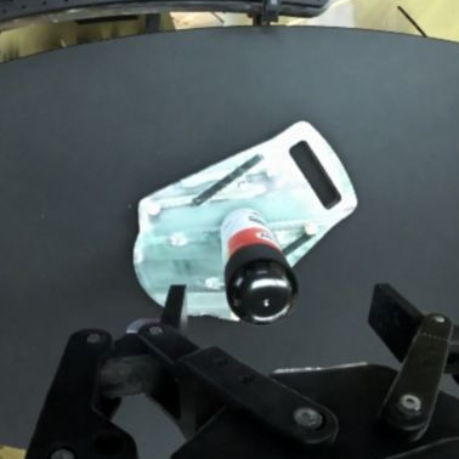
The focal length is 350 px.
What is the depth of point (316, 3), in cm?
35.1
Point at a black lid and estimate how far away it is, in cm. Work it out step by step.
Location: (266, 275)
Edge pixels: (227, 301), (292, 268)
Span in the image = √((292 - 227)² + (301 - 268)²) = 73 px
Actual span ≈ 5.0 cm
Distance = focal length · actual span / span in the image = 350 · 5.0 / 73 = 24.0 cm
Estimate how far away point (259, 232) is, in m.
0.303
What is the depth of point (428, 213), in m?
0.433
